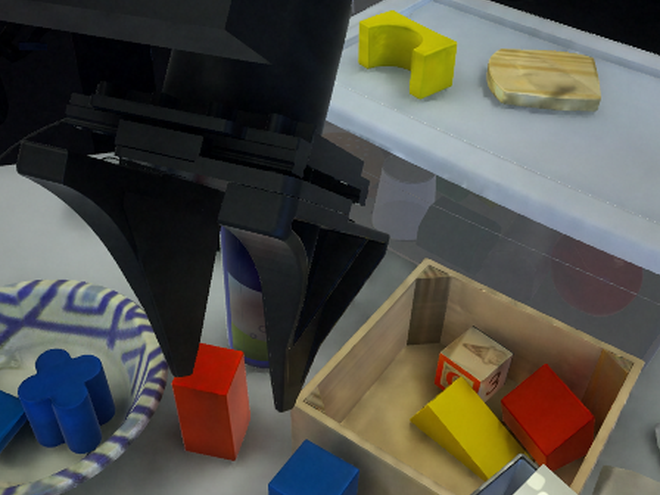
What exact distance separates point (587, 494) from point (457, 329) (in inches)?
4.55

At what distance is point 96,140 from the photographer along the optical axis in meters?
0.765

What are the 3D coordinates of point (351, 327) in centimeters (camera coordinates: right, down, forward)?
(1.4, 5.1, 48.3)

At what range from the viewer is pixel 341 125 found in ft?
1.530

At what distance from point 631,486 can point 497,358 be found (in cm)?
10.3

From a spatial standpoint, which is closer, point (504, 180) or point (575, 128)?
point (504, 180)

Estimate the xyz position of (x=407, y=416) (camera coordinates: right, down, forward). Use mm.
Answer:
(44, 96, 429)

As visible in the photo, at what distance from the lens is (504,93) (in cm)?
47.2

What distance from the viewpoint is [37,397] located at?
15.08 inches

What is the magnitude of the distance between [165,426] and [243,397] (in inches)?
2.14

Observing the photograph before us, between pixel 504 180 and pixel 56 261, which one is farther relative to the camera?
pixel 56 261

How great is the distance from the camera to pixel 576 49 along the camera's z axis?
1.763ft

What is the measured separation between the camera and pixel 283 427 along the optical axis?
1.393ft

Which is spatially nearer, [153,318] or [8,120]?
[153,318]

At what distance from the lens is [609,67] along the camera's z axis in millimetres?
521

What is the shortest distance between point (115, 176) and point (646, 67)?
1.306 feet

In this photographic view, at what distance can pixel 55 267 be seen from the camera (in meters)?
0.517
